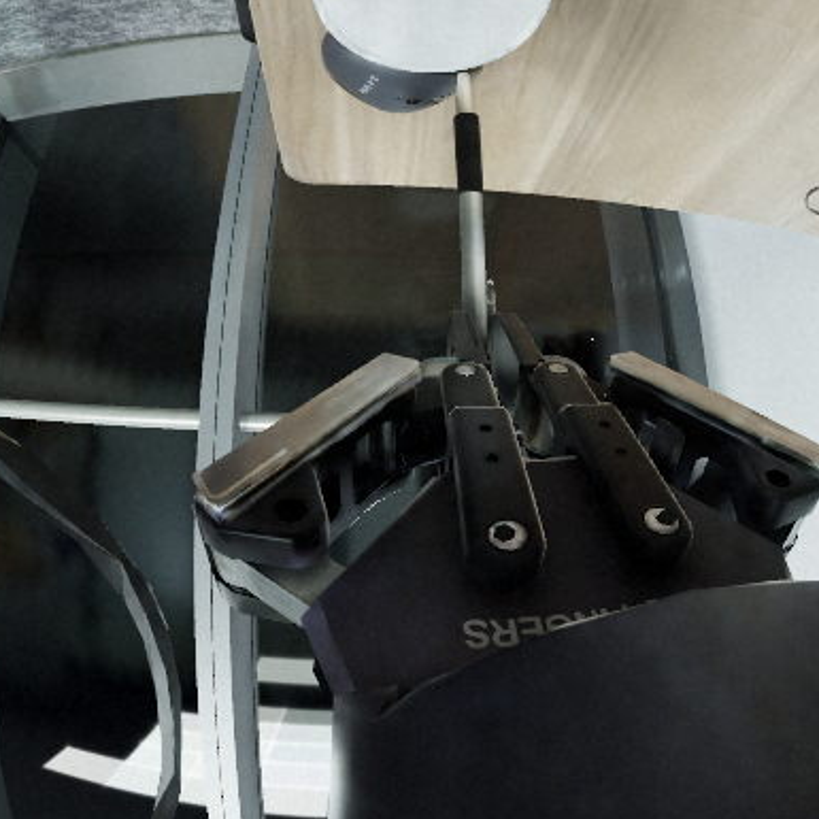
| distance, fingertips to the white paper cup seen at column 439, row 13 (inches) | 6.1 |
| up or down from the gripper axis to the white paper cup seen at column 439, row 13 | up |
